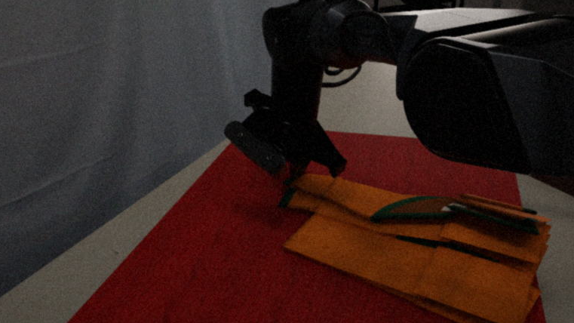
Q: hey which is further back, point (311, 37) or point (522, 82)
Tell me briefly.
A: Point (311, 37), it's more distant.
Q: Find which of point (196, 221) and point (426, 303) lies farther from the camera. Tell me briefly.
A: Point (196, 221) is the more distant one.
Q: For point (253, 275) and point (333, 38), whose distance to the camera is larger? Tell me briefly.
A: Point (253, 275) is deeper.
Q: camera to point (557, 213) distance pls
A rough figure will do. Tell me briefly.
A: Roughly 68 cm.
